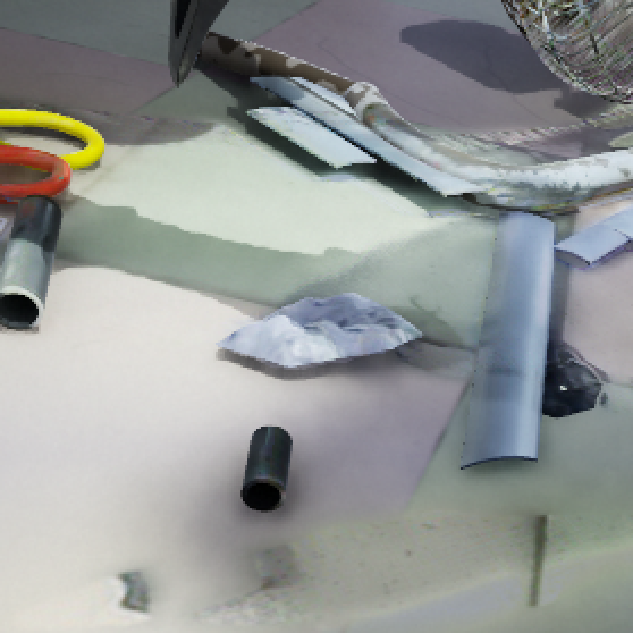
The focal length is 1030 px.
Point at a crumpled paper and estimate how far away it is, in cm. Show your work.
Position in the image: (321, 323)
Edge pixels: (219, 347), (403, 317)
Size in pixels = √((403 − 219)² + (347 − 317)²) = 186 px
Real size ≈ 9.4 cm
Depth = focal length × real size ÷ size in pixels = 1030 × 9.4 ÷ 186 = 52.1 cm
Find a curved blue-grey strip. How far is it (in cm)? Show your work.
Position in the image: (518, 361)
Edge pixels: (481, 338), (546, 347)
Size in pixels = √((546 − 481)² + (347 − 338)²) = 66 px
Real size ≈ 3.6 cm
Depth = focal length × real size ÷ size in pixels = 1030 × 3.6 ÷ 66 = 56.2 cm
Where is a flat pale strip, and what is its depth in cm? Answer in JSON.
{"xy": [332, 150], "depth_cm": 69.0}
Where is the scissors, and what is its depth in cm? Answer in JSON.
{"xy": [62, 169], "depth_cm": 61.1}
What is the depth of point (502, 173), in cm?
67.8
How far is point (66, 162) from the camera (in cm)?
62.7
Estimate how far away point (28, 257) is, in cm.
50.8
